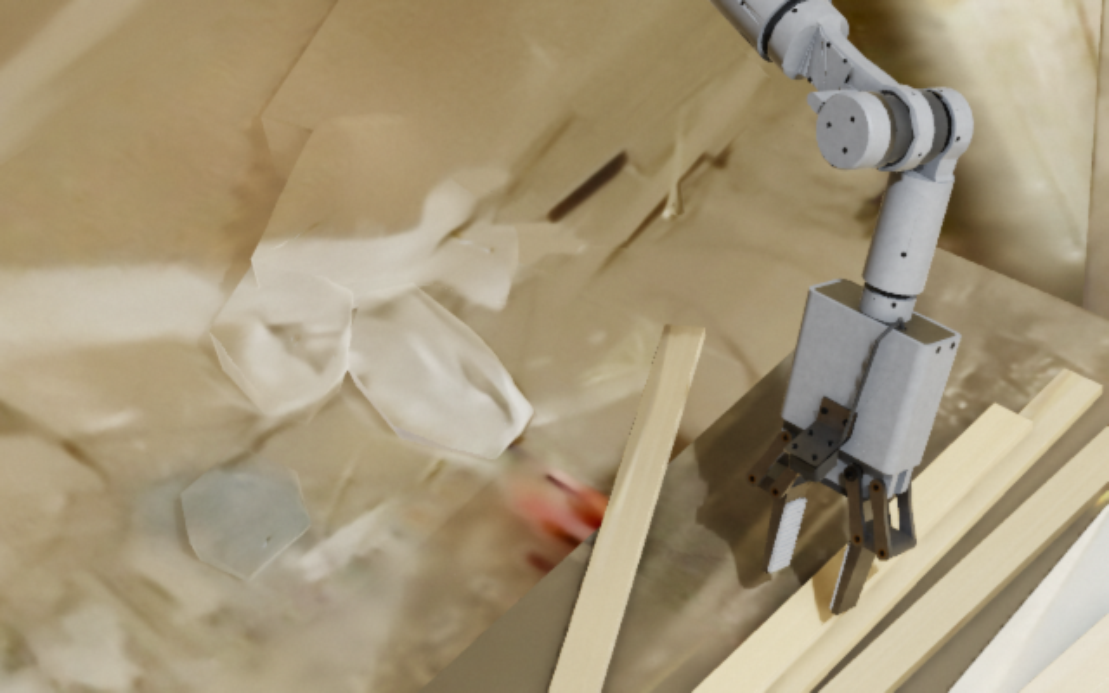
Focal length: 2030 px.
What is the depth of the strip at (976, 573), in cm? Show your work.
Real span ≈ 3.5 cm
Edges: (963, 558), (996, 594)
Span in pixels = √((996 − 963)² + (594 − 558)²) = 49 px
Depth = focal length × real span ÷ span in pixels = 2030 × 3.5 ÷ 49 = 145.0 cm
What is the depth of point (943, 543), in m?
1.434
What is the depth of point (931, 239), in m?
1.266
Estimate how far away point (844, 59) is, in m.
1.241
